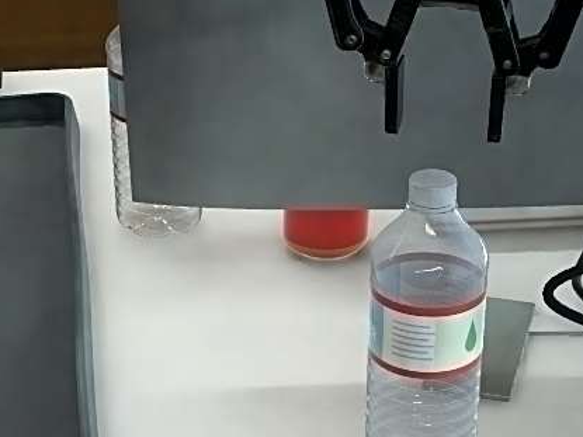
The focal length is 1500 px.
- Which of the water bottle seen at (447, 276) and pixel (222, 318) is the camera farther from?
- pixel (222, 318)
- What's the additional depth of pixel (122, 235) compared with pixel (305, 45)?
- ~25.0 centimetres
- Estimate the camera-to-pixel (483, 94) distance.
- ~94.1 centimetres
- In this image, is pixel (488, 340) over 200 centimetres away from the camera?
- no
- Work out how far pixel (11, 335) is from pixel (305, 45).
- ~29.3 centimetres
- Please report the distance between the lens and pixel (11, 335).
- ~103.4 centimetres
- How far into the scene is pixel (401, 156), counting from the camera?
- ~96.0 centimetres
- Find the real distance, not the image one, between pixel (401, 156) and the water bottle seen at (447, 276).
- ~18.2 centimetres
